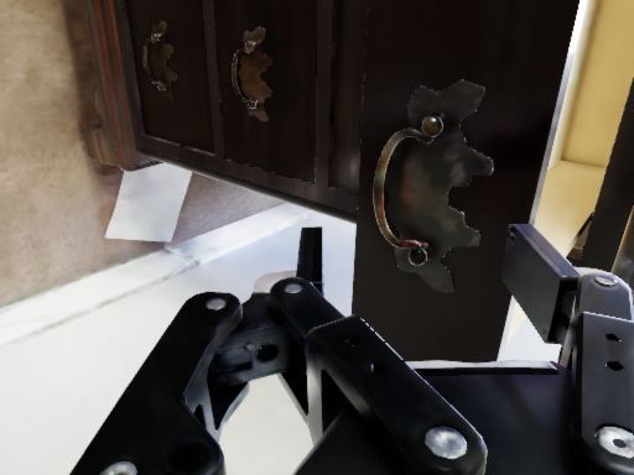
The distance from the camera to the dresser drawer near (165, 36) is 61.7 cm.
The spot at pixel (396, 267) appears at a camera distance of 25.0 cm.
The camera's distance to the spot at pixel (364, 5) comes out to 43.5 cm.
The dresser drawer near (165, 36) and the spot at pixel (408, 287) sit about 52.2 cm from each other.
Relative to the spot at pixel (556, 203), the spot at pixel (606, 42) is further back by 6.9 cm.
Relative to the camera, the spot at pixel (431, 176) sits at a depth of 21.8 cm.
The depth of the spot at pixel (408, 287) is 25.0 cm.
